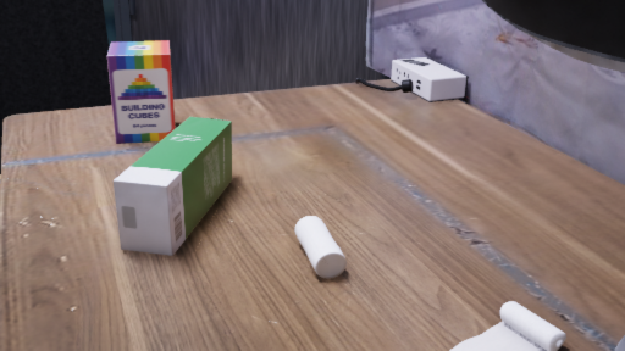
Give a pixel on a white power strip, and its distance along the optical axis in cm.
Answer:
[424, 78], 117.4 cm

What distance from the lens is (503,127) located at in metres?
1.059

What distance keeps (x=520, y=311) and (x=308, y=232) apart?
21.6 cm

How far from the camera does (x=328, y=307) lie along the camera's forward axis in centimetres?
60.8

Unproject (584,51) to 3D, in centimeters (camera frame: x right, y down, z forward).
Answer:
(4.4, -2.0, 11.0)

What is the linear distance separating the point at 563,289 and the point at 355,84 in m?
0.695

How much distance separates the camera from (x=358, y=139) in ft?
3.277

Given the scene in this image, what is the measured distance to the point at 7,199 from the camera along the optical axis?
79.7cm

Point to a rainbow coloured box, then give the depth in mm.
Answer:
[150, 79], 939 mm

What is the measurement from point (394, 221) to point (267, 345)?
0.257 metres

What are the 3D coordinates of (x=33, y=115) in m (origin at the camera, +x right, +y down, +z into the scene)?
(-0.435, -0.094, 1.073)

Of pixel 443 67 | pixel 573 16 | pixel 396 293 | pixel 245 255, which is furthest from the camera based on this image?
pixel 443 67

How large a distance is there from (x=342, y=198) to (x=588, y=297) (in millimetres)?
299

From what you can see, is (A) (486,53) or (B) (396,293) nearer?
(B) (396,293)

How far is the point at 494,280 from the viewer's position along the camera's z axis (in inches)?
25.74

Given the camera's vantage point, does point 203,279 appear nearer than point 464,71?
Yes

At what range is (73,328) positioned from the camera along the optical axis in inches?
22.61

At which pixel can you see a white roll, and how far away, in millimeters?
(307, 230), 685 millimeters

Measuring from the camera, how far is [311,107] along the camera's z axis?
1.131 m

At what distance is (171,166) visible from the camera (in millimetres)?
695
